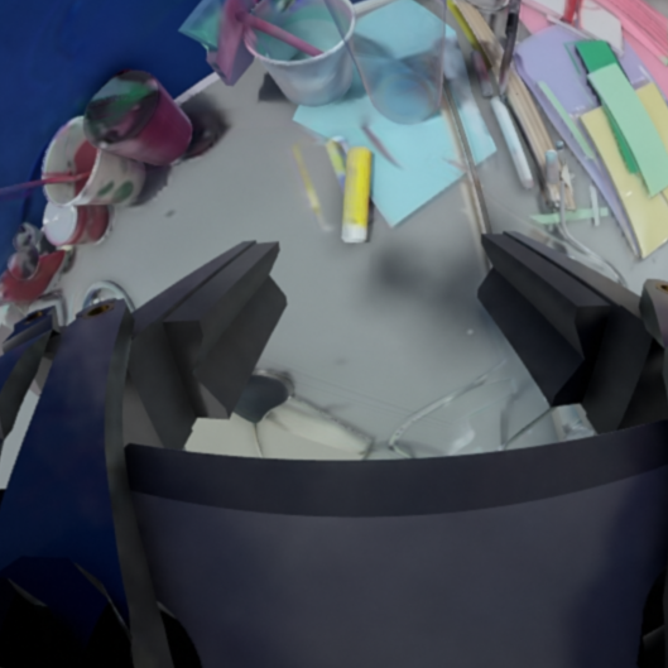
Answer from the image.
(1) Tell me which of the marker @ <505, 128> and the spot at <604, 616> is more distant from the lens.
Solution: The marker @ <505, 128>.
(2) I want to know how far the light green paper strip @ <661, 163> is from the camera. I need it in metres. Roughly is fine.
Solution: Approximately 0.20m.
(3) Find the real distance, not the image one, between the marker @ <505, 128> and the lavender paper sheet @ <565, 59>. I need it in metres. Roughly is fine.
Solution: Approximately 0.12m.
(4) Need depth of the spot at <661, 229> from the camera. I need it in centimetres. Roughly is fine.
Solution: Approximately 22cm.
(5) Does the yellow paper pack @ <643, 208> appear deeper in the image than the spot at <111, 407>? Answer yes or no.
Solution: Yes.
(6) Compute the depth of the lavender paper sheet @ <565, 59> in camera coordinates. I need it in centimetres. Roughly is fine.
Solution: Approximately 20cm.
